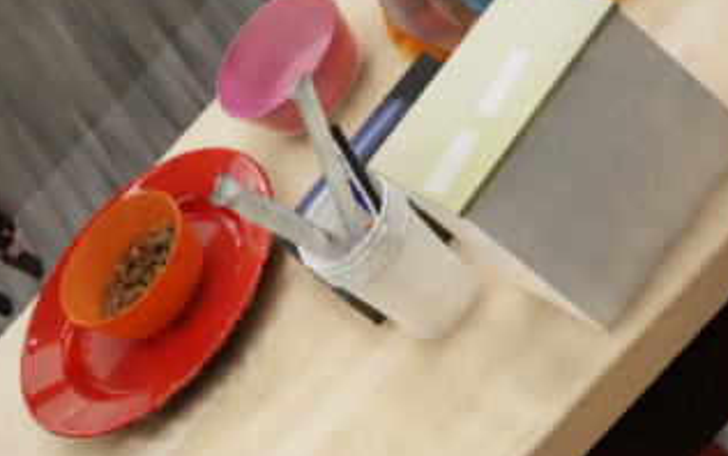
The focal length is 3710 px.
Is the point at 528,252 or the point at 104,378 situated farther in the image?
the point at 104,378

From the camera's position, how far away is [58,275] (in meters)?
2.892

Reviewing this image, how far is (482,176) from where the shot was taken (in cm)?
236.1

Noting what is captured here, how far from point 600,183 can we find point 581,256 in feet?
0.164

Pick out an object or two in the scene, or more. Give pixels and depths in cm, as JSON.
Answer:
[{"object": "black pen", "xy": [353, 160], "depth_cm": 252.4}, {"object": "pink container", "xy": [286, 21], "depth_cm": 286.1}, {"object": "orange bowl", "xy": [178, 270], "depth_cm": 276.2}]

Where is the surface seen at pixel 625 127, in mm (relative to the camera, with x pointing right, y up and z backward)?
(169, 65, -2403)

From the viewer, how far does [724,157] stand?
2.450 m

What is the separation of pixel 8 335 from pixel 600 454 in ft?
2.116

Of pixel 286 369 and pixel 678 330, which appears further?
pixel 286 369

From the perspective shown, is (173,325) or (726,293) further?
(173,325)

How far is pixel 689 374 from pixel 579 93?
0.726ft

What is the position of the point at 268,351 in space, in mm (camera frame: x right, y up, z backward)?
(-69, -89, -2692)

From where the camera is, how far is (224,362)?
2721 mm

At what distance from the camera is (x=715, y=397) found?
2489 mm

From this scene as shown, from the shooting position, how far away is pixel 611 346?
2438mm

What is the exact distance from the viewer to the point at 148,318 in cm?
276.6

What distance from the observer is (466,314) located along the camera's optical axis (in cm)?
256.0

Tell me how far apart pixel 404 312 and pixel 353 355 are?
91 millimetres
